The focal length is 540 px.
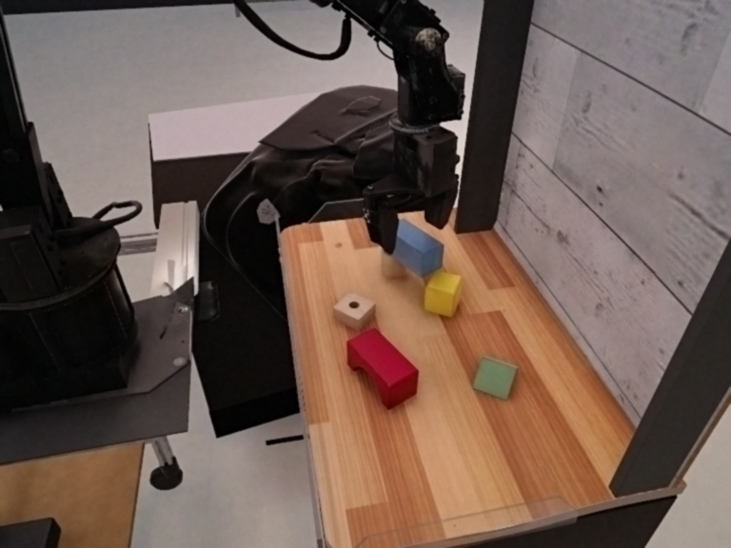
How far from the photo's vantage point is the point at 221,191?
29.03 inches

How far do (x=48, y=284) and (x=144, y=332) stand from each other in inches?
5.35

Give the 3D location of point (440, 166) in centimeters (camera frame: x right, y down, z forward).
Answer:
(5.7, -8.2, 41.3)

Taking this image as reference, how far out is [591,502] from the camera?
0.367 m

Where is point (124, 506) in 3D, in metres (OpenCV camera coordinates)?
(-0.335, 0.324, 0.753)

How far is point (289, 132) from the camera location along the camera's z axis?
826 mm

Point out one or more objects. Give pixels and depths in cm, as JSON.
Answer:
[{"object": "blue block", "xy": [422, 258], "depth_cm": 49.8}, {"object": "green triangle", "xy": [503, 378], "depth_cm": 43.7}, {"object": "beige block", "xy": [364, 308], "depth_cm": 50.3}, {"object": "red arch block", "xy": [395, 389], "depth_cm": 41.6}, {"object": "yellow block", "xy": [448, 284], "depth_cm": 50.5}]

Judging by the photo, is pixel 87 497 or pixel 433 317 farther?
pixel 87 497

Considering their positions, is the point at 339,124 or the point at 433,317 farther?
the point at 339,124

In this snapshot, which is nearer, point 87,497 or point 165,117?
point 87,497

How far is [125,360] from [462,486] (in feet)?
0.900

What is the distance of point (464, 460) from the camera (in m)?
0.392

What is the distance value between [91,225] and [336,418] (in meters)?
0.235

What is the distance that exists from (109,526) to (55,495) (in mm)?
104

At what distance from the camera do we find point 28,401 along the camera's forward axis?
1.333 feet

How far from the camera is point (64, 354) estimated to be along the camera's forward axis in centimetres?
38.8

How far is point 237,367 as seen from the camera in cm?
95.4

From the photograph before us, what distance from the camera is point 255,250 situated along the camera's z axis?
794 mm
